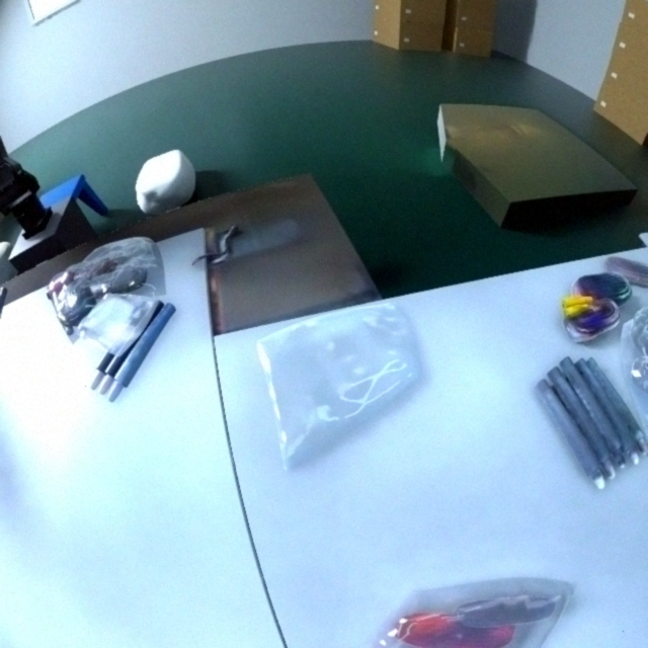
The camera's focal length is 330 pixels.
Please compute the straight-line distance between the surface at (269, 509) and the blue-grey pen at (598, 450). About 30 centimeters
How far is the surface at (71, 545) located from the clear bag at (319, 390)? About 29 centimeters
Give me the range from the camera to the surface at (260, 104). About 150 centimeters
How far into the scene is the blue-grey pen at (598, 450), counting from the camera? About 21 centimeters
The surface at (481, 172) is it farther from camera than the surface at (207, 425)? Write 1 for yes and 0 for no. 1
Camera-to-clear bag at (319, 390) range? About 27 centimeters
Depth to the surface at (401, 540), please. About 21 centimeters
